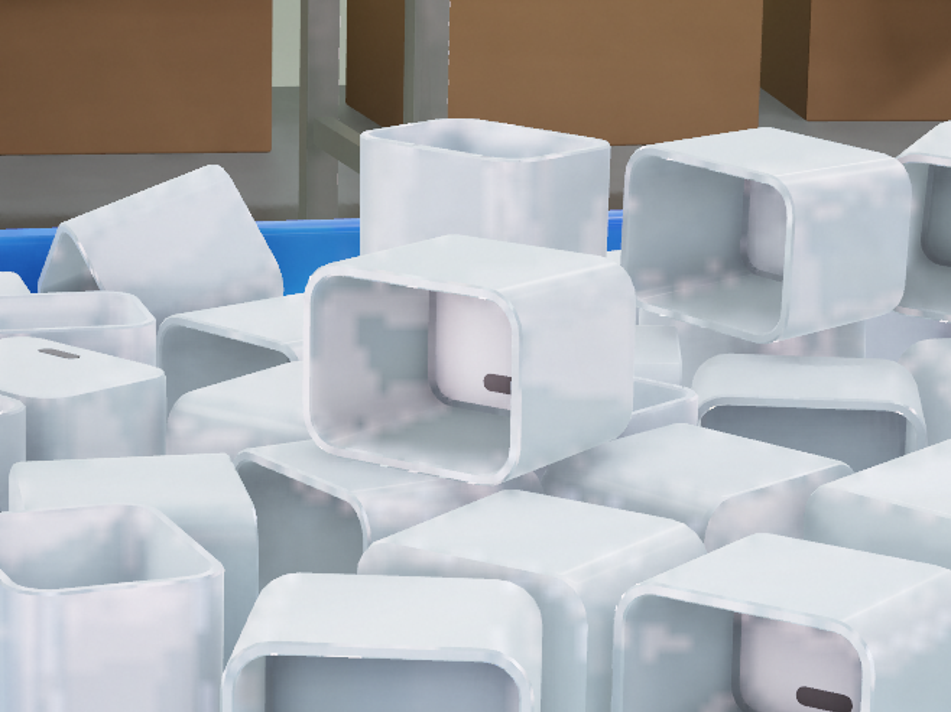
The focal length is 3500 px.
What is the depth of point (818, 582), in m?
0.46
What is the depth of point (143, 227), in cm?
62.9
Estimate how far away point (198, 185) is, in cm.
63.5
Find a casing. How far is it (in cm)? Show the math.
Pixel: (473, 397)
Opposite edges: (303, 354), (634, 364)
Span in pixels = sqrt((634 - 303)^2 + (364 - 354)^2) = 331 px
Actual span ≈ 4.9 cm
Distance from the camera = focal length * actual span / span in pixels = 3500 * 4.9 / 331 = 51.8 cm
